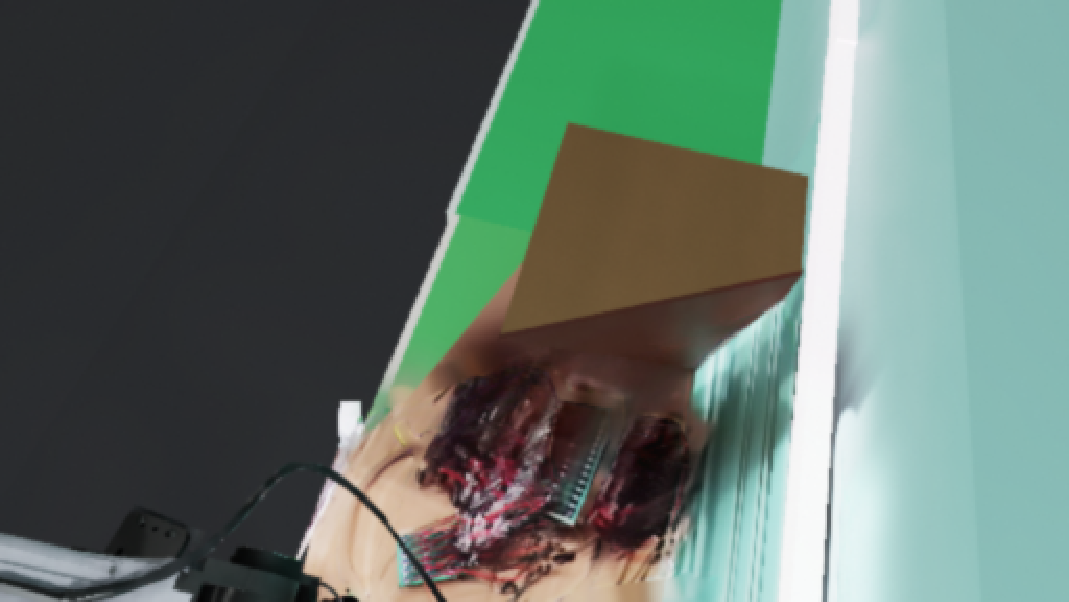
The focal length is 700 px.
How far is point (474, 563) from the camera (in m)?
0.726
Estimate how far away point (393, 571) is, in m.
0.729
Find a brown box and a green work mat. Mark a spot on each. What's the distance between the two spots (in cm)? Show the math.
Brown box: pixel (631, 272), depth ~ 67.1 cm
Green work mat: pixel (472, 270), depth ~ 92.0 cm
Offset across the image ~ 17.3 cm
Depth offset = 92.0 - 67.1 = 24.9 cm
Distance = sqrt(offset across the image**2 + depth offset**2) = sqrt(17.3**2 + 24.9**2) = 30.3 cm
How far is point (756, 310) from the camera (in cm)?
73.4
